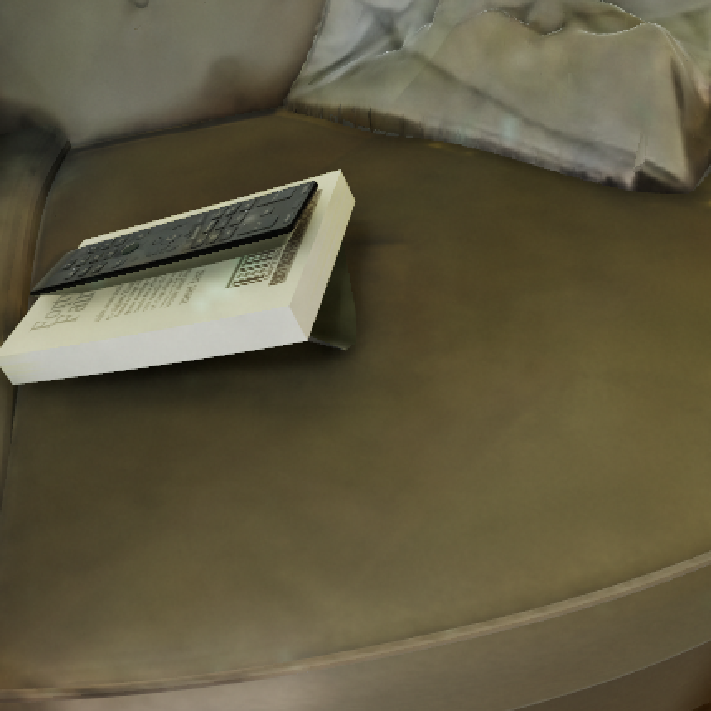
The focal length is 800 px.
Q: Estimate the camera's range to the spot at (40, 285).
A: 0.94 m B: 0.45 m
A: B: 0.45 m
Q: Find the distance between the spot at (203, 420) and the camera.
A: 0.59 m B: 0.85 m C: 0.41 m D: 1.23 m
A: C: 0.41 m
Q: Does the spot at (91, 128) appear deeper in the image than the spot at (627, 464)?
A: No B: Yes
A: B: Yes
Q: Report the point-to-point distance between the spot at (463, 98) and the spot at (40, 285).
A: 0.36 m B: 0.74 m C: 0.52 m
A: A: 0.36 m
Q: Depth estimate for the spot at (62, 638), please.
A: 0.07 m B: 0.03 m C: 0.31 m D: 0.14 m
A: C: 0.31 m
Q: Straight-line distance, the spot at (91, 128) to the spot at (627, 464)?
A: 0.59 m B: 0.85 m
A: A: 0.59 m
